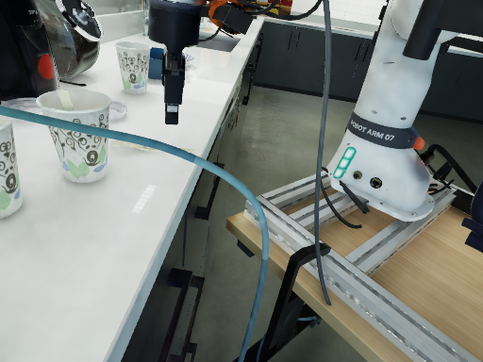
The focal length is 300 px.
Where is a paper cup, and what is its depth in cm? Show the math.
Location: (128, 59)
Endpoints: (133, 41), (133, 93)
Size in pixels = 93 - 41 = 52 px
Physical size ≈ 13.6 cm
Depth = focal length · physical size / size in pixels = 300 · 13.6 / 52 = 78.5 cm
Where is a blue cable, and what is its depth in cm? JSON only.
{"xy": [263, 225], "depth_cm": 35.9}
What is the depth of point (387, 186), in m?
0.573
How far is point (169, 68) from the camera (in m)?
0.435
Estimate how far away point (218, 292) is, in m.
1.362
